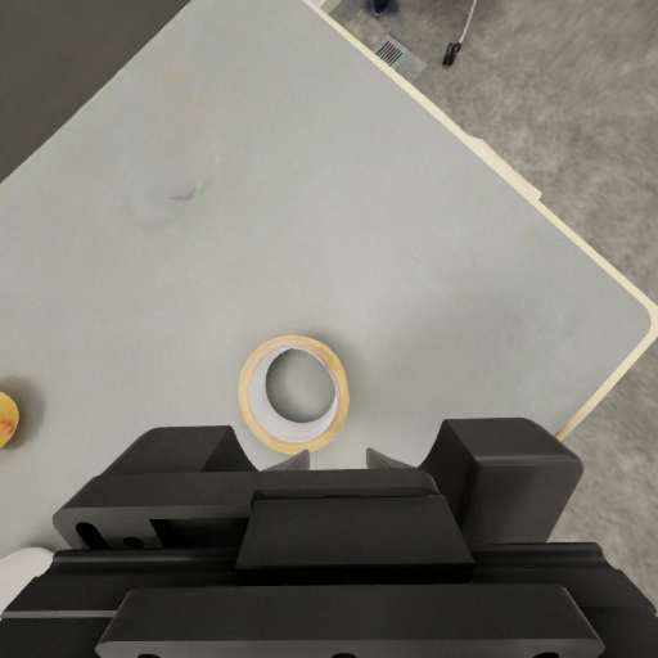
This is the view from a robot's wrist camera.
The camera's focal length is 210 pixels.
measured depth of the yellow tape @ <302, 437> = 18 cm.
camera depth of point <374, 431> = 21 cm.
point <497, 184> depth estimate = 22 cm.
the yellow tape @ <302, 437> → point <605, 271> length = 34 cm.
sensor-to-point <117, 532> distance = 3 cm.
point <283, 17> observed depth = 24 cm.
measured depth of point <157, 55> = 25 cm.
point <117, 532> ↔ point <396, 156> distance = 31 cm.
